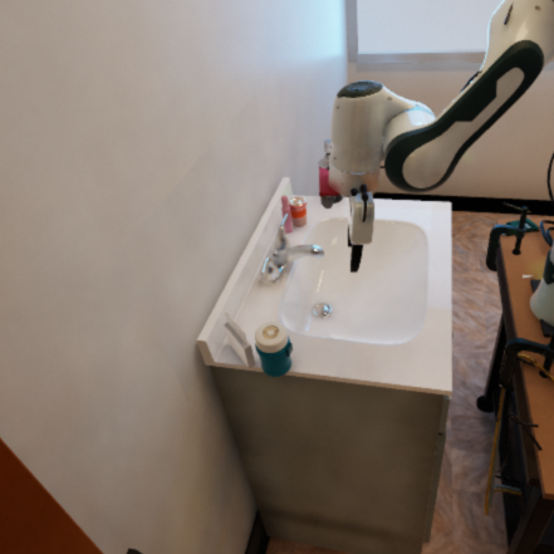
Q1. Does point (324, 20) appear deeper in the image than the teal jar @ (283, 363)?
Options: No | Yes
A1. Yes

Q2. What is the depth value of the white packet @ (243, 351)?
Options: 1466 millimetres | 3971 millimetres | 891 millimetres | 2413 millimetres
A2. 891 millimetres

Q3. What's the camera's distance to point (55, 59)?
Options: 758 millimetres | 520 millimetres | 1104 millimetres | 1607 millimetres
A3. 520 millimetres

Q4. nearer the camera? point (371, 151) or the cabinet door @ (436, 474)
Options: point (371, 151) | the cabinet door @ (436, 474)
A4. point (371, 151)

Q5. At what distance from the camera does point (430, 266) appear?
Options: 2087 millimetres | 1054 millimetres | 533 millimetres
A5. 1054 millimetres

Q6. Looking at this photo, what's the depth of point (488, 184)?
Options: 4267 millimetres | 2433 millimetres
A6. 2433 millimetres

